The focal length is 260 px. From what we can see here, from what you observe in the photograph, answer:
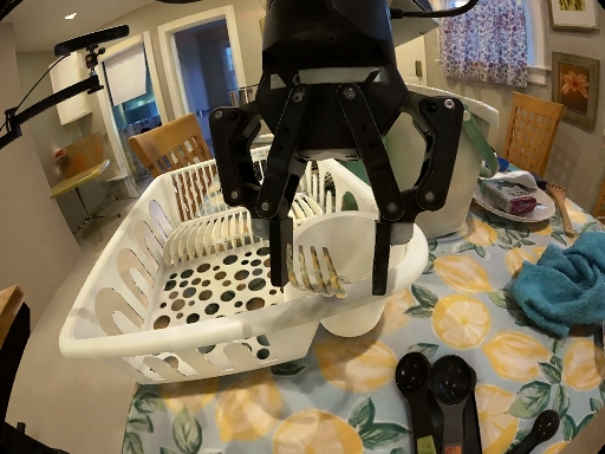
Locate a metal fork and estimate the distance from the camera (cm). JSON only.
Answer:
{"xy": [325, 290], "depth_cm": 12.8}

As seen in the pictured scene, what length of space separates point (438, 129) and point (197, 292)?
33.3 centimetres

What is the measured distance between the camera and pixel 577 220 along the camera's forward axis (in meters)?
0.325

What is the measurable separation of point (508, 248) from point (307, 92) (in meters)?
0.397

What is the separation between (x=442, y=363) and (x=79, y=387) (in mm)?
1623

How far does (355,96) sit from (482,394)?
26.9 centimetres

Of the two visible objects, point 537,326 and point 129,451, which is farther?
point 537,326

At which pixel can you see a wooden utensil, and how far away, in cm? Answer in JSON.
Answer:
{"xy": [554, 190], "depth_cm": 41.2}

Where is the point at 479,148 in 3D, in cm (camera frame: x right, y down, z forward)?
(22.3, -9.9, 25.9)

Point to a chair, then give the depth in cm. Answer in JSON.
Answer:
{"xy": [179, 134], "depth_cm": 75.7}

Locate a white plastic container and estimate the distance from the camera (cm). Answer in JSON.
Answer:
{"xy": [278, 319], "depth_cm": 15.3}

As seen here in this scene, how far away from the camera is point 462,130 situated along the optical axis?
0.851ft

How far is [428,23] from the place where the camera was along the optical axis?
0.420 ft

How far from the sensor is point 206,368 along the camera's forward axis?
203 mm

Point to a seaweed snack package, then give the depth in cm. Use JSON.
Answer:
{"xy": [521, 199], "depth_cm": 35.7}

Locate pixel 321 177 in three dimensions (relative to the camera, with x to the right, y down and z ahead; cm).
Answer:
(3.2, -8.2, 42.1)

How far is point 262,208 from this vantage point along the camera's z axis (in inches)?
5.13

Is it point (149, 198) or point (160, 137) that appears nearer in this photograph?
point (149, 198)

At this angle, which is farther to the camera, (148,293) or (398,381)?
(148,293)

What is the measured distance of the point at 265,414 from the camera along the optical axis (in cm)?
19.2

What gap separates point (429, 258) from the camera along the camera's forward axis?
33.7 centimetres

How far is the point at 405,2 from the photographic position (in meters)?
0.112

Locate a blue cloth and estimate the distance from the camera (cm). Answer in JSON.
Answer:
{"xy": [576, 268], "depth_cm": 19.4}
